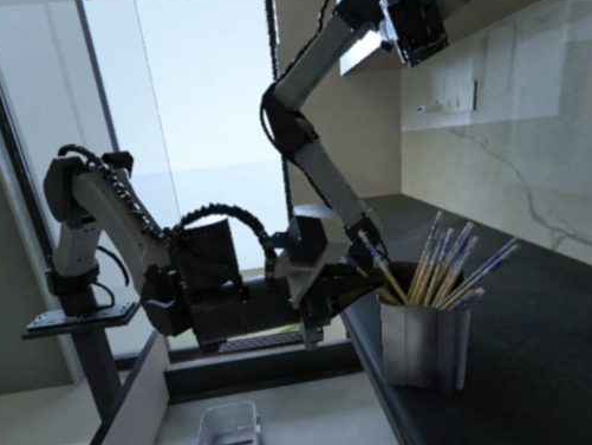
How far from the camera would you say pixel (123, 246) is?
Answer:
~402mm
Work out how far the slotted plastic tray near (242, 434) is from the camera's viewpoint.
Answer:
~611mm
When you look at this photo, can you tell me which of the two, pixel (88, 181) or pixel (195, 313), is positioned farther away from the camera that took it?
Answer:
pixel (88, 181)
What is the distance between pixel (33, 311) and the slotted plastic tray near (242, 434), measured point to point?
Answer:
~1639mm
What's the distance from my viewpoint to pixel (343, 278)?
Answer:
~337mm
